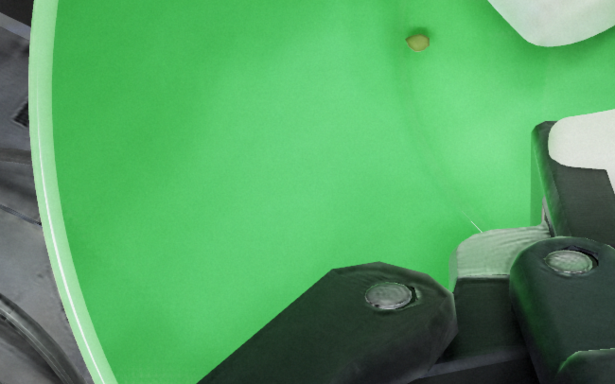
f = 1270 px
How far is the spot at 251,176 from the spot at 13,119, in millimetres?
~657 mm
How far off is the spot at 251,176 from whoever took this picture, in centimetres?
~17.4 cm
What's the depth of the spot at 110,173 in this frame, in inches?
~5.9 in
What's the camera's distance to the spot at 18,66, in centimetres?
~88.7 cm
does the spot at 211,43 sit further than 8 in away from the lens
no
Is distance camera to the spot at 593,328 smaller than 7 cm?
no
